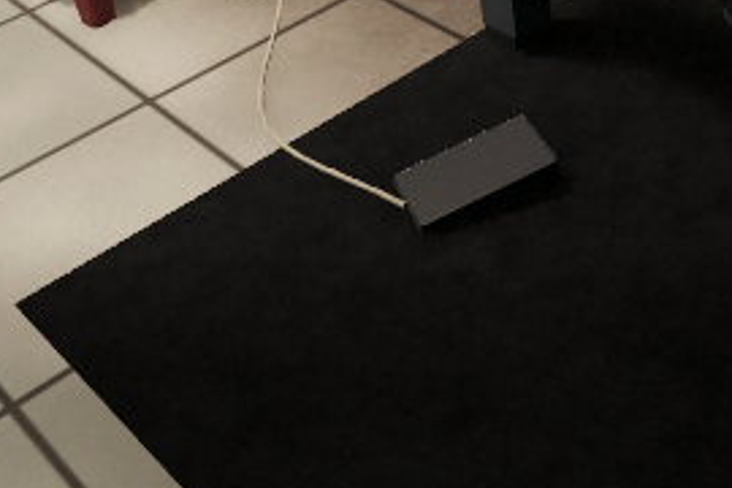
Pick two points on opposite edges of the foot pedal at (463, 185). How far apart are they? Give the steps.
Real span ~ 13.3 cm
Edge pixels: (409, 211), (547, 146)
Apparent span = sqrt((547 - 409)**2 + (211 - 146)**2) = 153 px
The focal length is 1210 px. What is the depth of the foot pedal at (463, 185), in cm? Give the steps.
Depth = focal length * real span / apparent span = 1210 * 13.3 / 153 = 105.2 cm
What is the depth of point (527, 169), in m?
1.046
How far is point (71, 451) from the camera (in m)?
0.883
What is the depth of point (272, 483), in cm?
84.0
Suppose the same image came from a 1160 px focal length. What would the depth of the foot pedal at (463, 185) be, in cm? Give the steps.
Depth = focal length * real span / apparent span = 1160 * 13.3 / 153 = 100.8 cm
